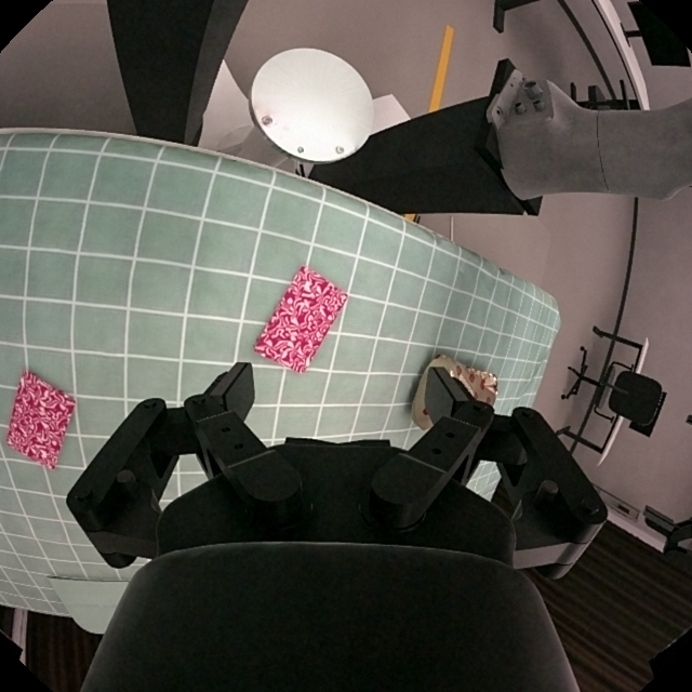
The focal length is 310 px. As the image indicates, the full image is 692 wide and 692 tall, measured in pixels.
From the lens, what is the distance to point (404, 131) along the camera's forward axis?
0.478 meters

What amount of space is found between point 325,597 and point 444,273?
367mm

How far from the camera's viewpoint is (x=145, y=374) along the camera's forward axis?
0.715ft

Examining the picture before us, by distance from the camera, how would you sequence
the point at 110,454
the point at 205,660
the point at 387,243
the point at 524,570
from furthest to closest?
the point at 524,570
the point at 387,243
the point at 110,454
the point at 205,660

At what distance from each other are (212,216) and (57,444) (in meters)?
0.242

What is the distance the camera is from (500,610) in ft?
0.069

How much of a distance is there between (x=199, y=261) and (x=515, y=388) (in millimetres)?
570

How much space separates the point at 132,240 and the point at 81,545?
33.3cm

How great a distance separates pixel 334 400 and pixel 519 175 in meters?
0.371

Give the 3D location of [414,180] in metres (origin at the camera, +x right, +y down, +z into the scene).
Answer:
(0.115, -0.278, 0.464)

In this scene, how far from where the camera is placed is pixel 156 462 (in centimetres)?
9.5

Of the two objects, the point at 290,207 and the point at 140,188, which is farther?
the point at 290,207

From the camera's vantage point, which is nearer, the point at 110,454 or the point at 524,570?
the point at 110,454

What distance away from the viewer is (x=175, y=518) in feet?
0.178

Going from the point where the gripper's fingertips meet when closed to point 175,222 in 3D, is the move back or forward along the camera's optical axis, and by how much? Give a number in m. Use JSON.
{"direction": "forward", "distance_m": 0.043}

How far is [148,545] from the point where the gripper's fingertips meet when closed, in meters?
0.115

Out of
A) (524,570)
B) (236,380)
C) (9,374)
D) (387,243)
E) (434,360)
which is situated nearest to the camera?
(236,380)

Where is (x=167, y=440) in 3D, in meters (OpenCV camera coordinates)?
(-0.064, 0.034, 0.096)

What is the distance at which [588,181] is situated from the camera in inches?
10.19

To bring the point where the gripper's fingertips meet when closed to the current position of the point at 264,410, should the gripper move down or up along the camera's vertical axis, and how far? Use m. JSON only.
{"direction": "down", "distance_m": 0.045}

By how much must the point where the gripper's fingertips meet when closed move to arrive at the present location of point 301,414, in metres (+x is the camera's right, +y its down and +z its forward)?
(-0.042, 0.053, 0.154)

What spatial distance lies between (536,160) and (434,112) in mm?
231

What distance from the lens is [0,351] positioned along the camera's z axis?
14.0 centimetres

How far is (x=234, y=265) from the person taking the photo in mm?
232

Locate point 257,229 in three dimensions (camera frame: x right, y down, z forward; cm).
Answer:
(-7.1, -9.3, 23.2)

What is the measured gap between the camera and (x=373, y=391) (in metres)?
0.348

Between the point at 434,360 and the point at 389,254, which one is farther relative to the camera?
the point at 434,360
